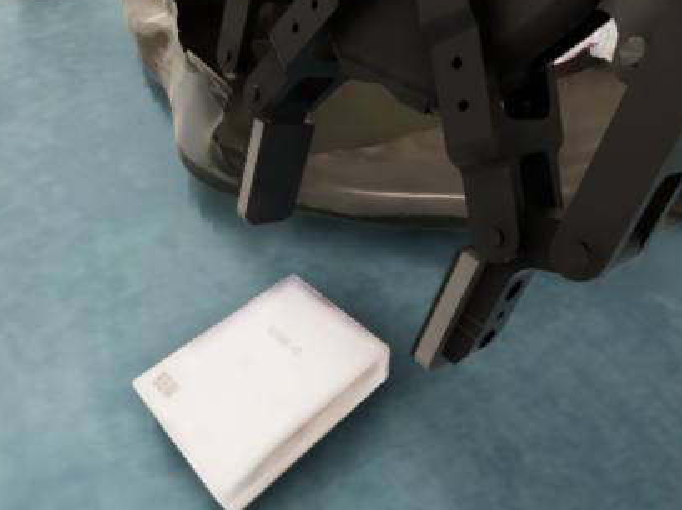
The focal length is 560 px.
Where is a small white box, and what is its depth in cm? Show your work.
Pixel: (222, 382)
Edge pixels: (180, 451), (356, 321)
Size in pixels = sqrt((356 - 180)^2 + (451 - 321)^2) = 219 px
Actual size ≈ 7.5 cm
Depth = focal length * actual size / size in pixels = 560 * 7.5 / 219 = 19.2 cm
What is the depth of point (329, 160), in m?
0.266
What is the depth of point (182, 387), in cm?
19.2
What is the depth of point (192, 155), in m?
0.261
